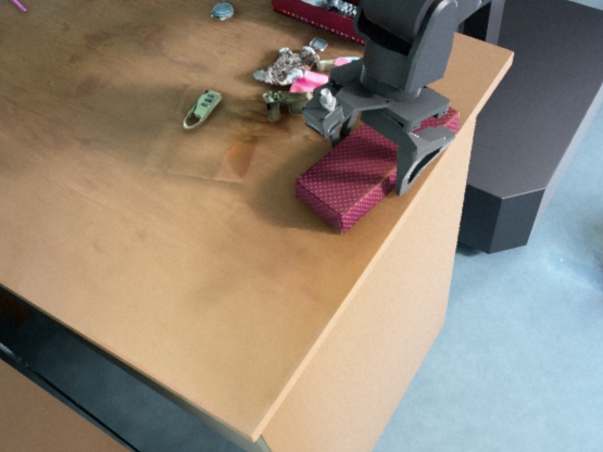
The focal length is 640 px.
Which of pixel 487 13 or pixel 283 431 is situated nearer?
pixel 283 431

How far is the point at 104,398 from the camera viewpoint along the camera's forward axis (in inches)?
53.08

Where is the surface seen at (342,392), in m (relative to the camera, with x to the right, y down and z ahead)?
(0.053, 0.214, 0.822)

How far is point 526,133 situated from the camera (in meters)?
1.285

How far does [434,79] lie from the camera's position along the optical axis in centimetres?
57.3

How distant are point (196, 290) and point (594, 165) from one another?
1230mm

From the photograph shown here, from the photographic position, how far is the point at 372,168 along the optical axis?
2.090ft

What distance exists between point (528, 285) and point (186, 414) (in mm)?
769

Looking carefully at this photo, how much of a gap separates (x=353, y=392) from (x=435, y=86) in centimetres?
42.4

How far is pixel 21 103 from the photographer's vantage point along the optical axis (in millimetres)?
788

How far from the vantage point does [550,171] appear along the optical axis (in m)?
1.228

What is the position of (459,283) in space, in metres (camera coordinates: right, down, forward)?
(0.346, 0.125, 1.391)

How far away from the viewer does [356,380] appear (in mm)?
863

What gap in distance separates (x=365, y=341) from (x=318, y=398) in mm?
112

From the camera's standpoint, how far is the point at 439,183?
2.623 ft

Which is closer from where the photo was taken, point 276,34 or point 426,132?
point 426,132

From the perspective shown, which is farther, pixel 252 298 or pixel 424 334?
pixel 424 334

